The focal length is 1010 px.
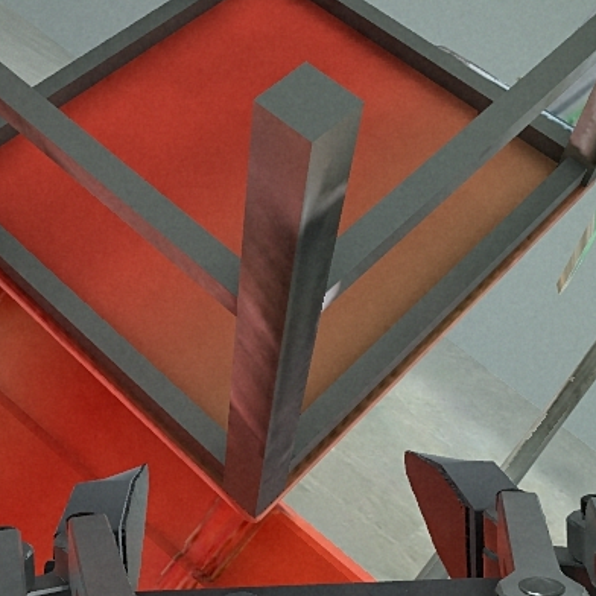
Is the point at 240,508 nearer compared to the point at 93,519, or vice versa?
the point at 93,519

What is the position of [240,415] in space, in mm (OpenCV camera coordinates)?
(-29, 59, 511)

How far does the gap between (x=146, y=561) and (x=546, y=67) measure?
42.5 cm

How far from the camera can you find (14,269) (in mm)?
653

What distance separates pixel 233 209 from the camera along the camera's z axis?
718 millimetres

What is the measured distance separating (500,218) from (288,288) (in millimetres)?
378

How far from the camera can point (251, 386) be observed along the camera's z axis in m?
0.478

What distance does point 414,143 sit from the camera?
0.767 meters

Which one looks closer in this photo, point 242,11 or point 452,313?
point 452,313

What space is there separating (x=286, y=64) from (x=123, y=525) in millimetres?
664

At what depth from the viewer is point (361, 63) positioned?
809 millimetres

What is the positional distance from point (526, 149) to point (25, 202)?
0.376 m

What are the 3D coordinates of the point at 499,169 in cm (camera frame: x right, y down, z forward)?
(15.0, -9.6, 76.0)

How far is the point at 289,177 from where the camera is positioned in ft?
1.120

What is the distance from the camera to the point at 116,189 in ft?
1.532

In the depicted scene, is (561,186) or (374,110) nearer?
(561,186)

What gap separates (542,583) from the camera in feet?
0.423
